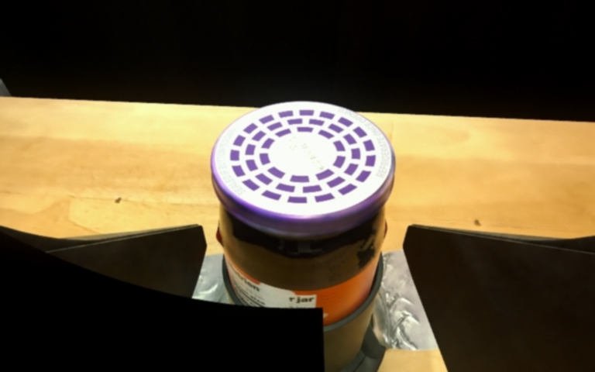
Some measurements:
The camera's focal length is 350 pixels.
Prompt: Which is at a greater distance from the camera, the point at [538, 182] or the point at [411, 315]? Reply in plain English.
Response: Seen from the camera, of the point at [538, 182] and the point at [411, 315] the further one is the point at [538, 182].

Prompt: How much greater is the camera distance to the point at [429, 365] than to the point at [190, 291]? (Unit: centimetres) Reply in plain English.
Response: The difference in camera distance, the point at [429, 365] minus the point at [190, 291], is 8.7 centimetres.

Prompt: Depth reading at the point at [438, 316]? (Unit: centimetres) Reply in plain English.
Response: Measured from the camera, the point at [438, 316] is 10.1 centimetres away.

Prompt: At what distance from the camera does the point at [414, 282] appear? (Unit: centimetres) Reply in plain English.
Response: The distance from the camera to the point at [414, 282] is 11.8 centimetres.

